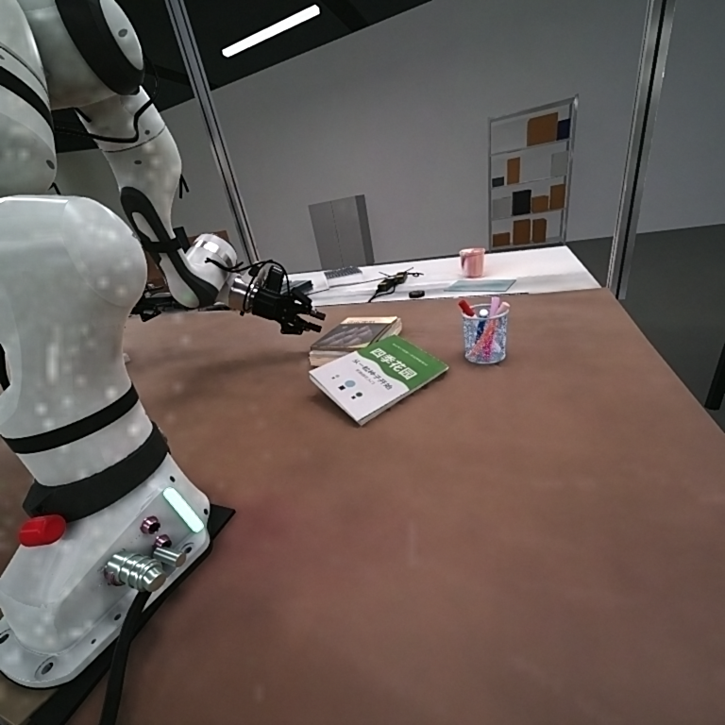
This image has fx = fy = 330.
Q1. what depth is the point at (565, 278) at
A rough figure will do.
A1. 1.13 meters

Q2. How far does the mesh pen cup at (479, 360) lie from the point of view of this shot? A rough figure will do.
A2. 0.72 meters

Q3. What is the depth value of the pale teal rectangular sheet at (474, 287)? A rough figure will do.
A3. 1.21 meters

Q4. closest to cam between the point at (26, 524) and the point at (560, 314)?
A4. the point at (26, 524)

